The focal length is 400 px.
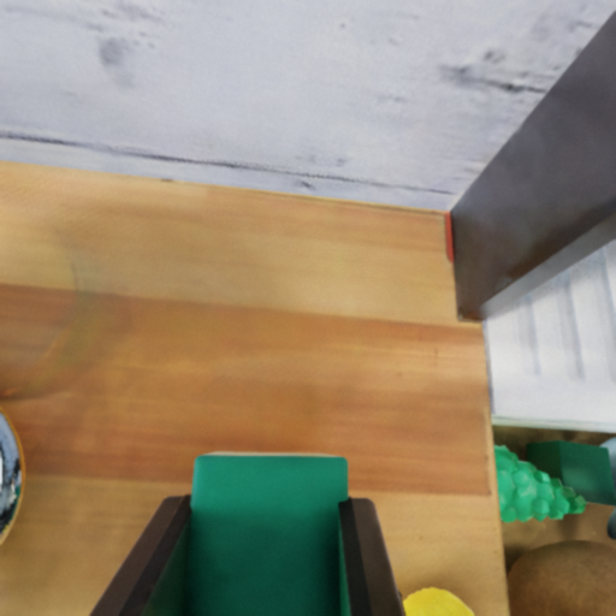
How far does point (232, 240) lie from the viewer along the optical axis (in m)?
0.16

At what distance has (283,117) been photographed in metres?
0.13

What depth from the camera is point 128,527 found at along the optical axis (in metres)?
0.12

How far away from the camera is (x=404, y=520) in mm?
131

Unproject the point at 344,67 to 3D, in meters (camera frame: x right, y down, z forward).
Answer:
(0.010, -0.067, 0.111)

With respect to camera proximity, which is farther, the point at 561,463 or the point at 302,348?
the point at 561,463

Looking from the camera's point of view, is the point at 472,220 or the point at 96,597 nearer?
the point at 96,597

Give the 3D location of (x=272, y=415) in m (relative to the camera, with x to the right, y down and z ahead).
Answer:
(-0.012, 0.037, 0.136)

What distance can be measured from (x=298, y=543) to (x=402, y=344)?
0.09 m

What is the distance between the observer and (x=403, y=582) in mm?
125

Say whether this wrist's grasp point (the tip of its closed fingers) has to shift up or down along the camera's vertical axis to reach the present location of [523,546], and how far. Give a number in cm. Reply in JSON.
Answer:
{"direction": "down", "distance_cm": 8.3}

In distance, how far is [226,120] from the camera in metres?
0.13

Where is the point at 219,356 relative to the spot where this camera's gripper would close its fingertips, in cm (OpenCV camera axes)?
(-2.3, -3.1, 6.1)

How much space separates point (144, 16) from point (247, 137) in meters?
0.04

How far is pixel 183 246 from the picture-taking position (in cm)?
15.2

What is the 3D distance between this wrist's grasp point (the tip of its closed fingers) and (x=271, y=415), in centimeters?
5.8

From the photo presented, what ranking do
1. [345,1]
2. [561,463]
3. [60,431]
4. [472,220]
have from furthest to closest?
[561,463] > [472,220] > [60,431] > [345,1]

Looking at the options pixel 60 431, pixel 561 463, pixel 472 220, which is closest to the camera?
pixel 60 431

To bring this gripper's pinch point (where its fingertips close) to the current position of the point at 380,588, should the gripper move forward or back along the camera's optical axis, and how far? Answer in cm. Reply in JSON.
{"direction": "back", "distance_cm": 2.5}

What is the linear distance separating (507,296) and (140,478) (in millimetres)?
132

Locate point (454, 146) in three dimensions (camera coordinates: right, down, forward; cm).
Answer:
(5.0, -5.5, 13.7)

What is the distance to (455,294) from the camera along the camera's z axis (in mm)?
160

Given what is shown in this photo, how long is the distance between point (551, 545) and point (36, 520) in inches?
8.74

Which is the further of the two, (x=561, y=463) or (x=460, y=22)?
(x=561, y=463)

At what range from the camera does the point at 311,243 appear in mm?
159

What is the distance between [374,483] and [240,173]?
4.84 inches
